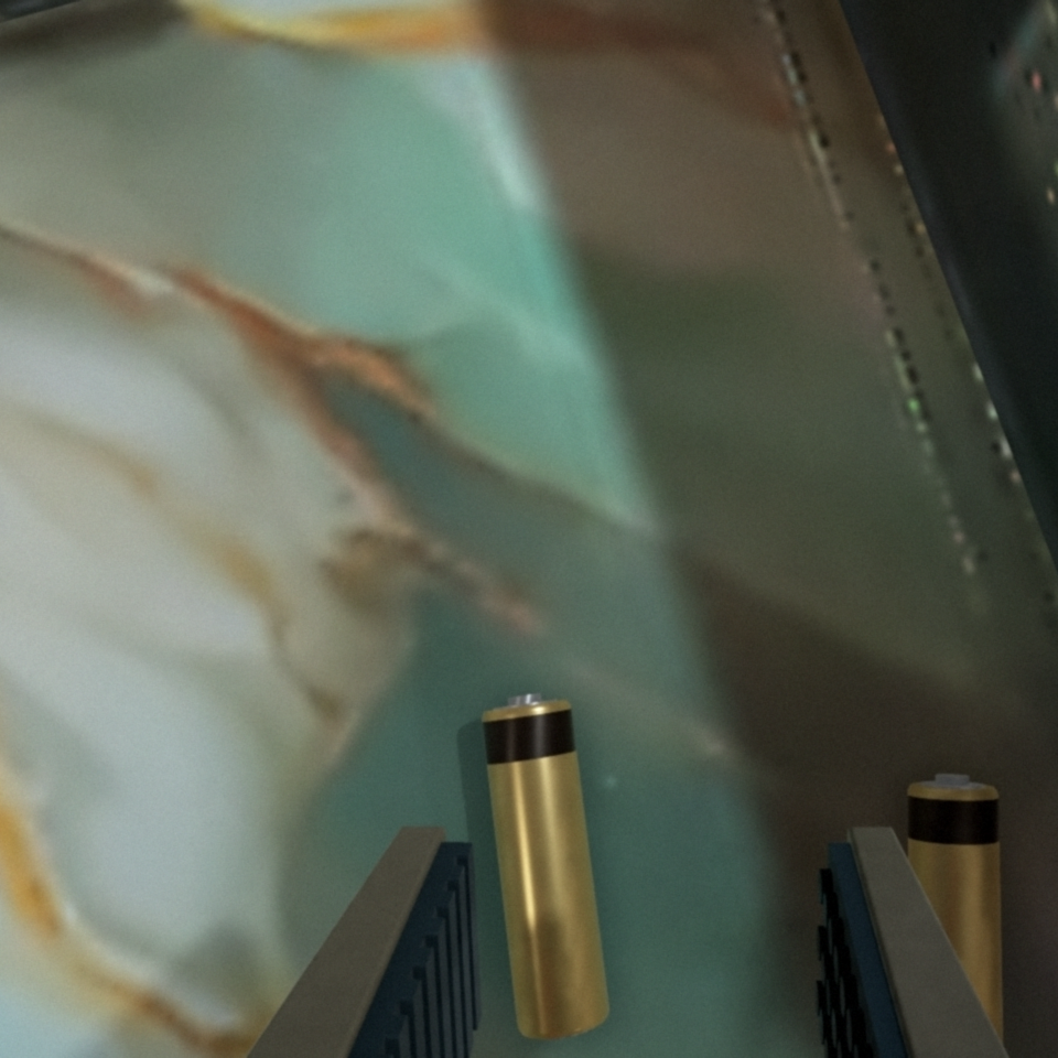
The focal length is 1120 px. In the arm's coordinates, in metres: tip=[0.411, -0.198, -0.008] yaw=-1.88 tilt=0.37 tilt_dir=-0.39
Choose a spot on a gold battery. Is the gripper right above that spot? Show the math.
Gold battery: pixel (526, 822)
Where the gripper would land: (652, 829)
Offset right in the picture ≈ -0.019 m
Offset up in the picture ≈ 0.003 m
Picture right, in the arm's axes = (cos(yaw), sin(yaw)) = (cos(-1.88), sin(-1.88)) = (-0.304, -0.953)
Picture up, in the arm's axes = (-sin(yaw), cos(yaw)) = (0.953, -0.304)
Move = offset right × picture right + offset up × picture up = -0.019 × (-0.304, -0.953) + 0.003 × (0.953, -0.304) = (0.009, 0.017) m
Goal = tip + move = (0.411, -0.198) + (0.009, 0.017) = (0.420, -0.181) m
Distance to move = √(0.009² + 0.017²) = 0.019 m
Lined up (within 0.02 m)? 0.019 < 0.02, so yes
